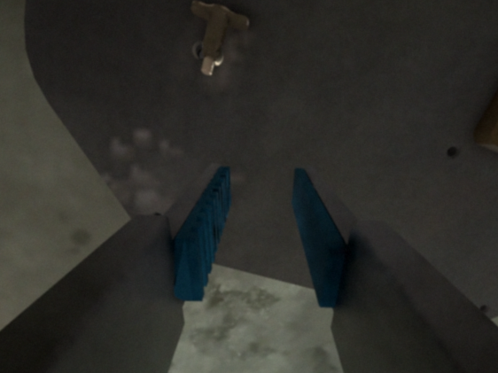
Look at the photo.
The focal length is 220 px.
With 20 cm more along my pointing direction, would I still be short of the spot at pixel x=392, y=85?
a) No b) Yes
a
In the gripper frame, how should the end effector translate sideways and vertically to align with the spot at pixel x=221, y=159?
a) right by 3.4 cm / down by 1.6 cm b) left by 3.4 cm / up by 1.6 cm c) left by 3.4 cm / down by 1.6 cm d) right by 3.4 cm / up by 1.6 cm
c
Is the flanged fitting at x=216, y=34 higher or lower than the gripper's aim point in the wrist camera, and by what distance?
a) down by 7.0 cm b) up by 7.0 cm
b
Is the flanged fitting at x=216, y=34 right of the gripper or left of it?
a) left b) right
a
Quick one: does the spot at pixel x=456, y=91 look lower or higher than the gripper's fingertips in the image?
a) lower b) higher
b
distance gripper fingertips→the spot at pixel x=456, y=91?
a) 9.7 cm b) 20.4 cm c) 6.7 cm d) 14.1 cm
b
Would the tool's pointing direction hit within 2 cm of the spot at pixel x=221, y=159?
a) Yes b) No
b
